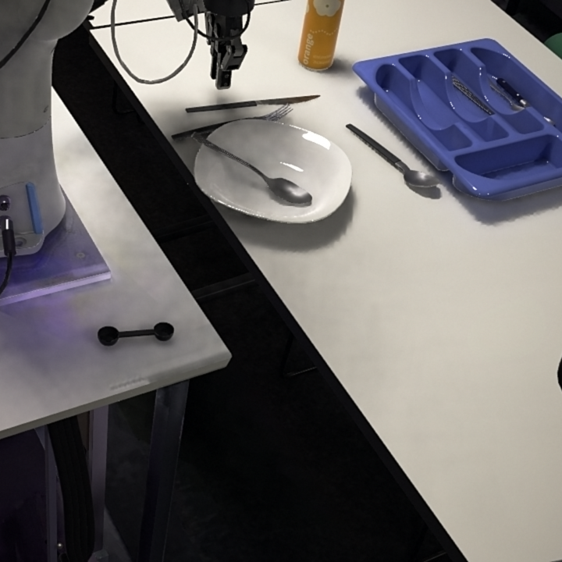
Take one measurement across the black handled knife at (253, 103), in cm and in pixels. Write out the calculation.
Actual span ≈ 20.7 cm
Edge pixels: (185, 110), (314, 98)
Span in pixels = √((314 − 185)² + (110 − 98)²) = 130 px
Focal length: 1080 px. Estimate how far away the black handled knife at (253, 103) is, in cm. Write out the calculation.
Distance = focal length × actual span ÷ span in pixels = 1080 × 20.7 ÷ 130 = 172.0 cm
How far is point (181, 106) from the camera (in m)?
1.610
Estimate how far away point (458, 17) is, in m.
1.919
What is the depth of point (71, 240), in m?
1.318
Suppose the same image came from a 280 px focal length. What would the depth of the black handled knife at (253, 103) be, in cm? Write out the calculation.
Distance = focal length × actual span ÷ span in pixels = 280 × 20.7 ÷ 130 = 44.6 cm
